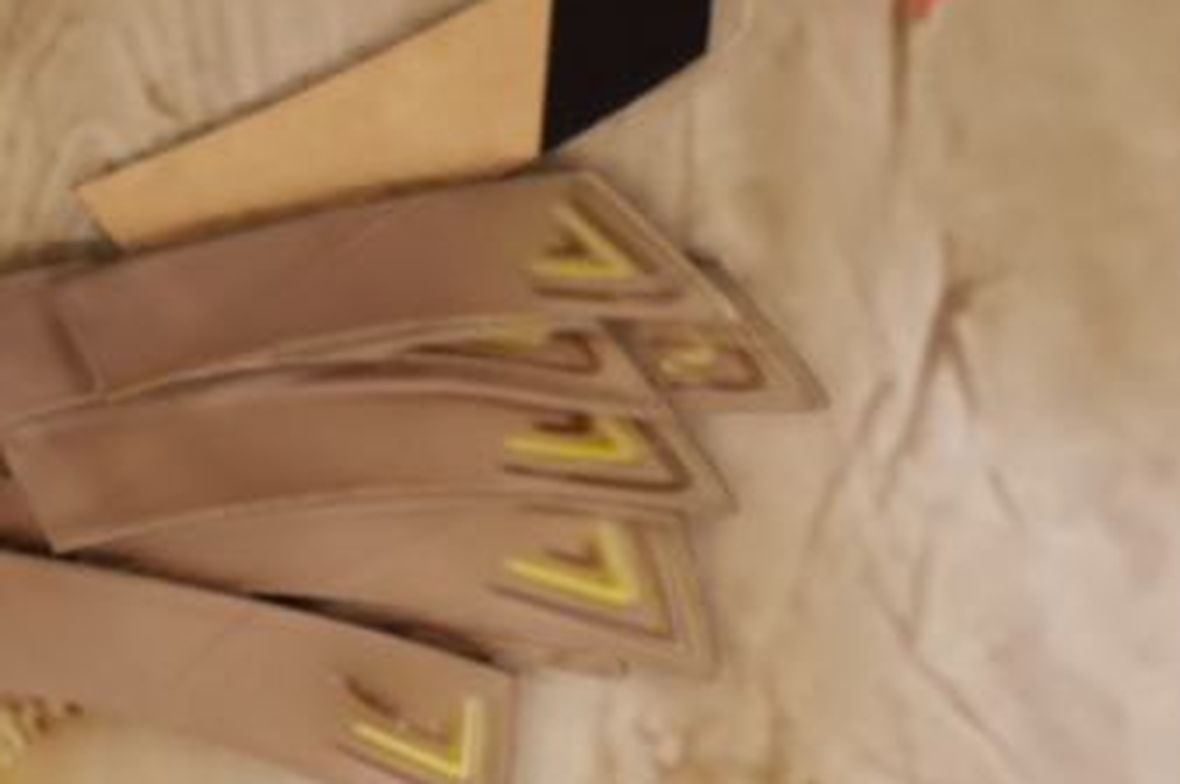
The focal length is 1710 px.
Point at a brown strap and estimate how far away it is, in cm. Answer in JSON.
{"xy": [474, 631], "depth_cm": 39.4}
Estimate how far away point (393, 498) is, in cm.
38.9
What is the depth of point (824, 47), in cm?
40.0
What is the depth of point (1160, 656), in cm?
40.6
